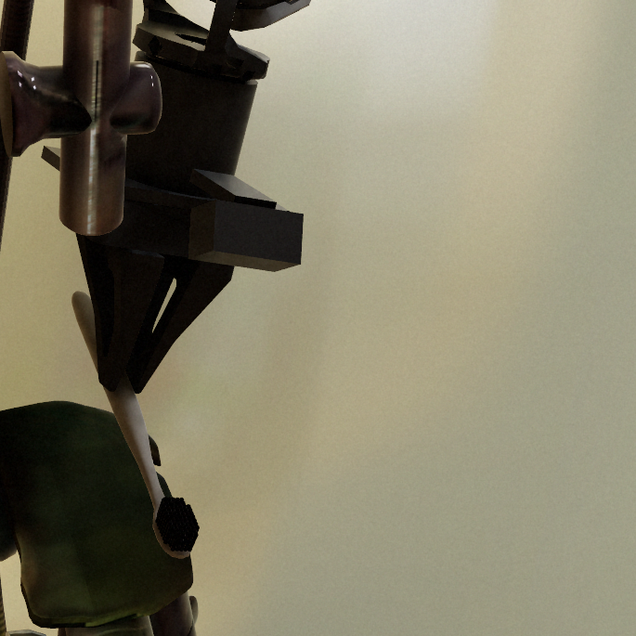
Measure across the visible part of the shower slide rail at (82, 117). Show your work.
Physical size ≈ 6.4 cm
Edge pixels: (0, 117), (160, 117)
Size in pixels = 160 − 0 = 160 px
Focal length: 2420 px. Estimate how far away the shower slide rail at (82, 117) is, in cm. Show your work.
Distance from the camera = focal length × physical size ÷ size in pixels = 2420 × 6.4 ÷ 160 = 96.8 cm
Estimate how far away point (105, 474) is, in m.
1.163
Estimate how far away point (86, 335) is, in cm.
116.0
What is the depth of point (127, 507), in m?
1.147
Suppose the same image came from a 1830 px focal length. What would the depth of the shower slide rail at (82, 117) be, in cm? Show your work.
Distance from the camera = focal length × physical size ÷ size in pixels = 1830 × 6.4 ÷ 160 = 73.2 cm
